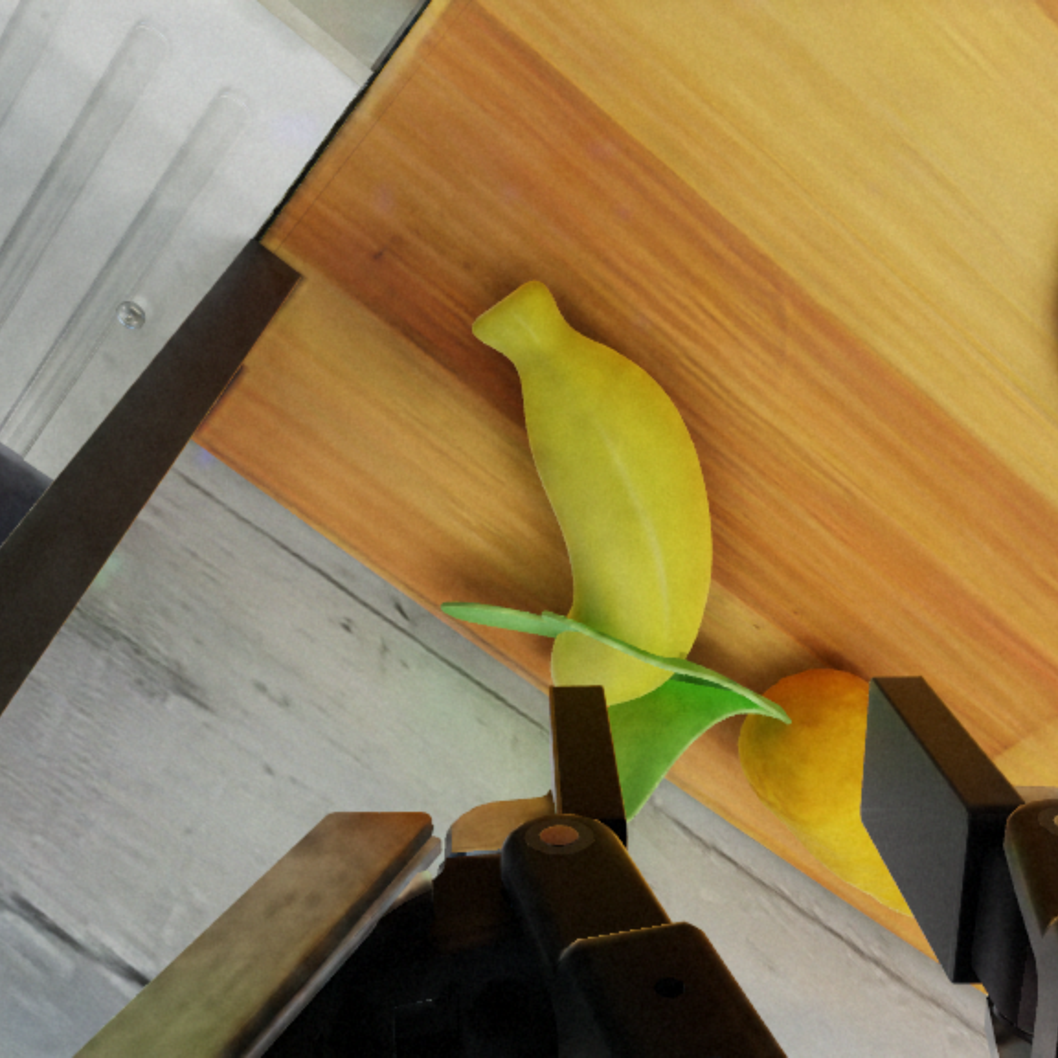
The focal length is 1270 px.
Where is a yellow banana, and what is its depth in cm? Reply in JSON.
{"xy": [592, 397], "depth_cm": 23.2}
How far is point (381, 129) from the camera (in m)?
0.235
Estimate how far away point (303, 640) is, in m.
0.260
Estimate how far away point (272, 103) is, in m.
0.235
